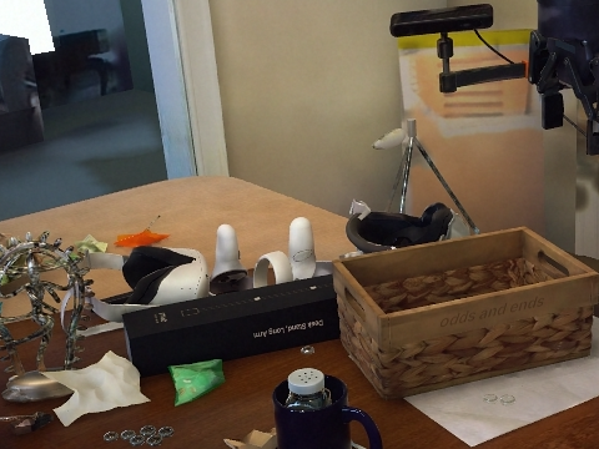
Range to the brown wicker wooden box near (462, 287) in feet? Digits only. 4.4
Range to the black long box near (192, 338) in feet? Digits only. 4.2
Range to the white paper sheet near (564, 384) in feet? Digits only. 3.8
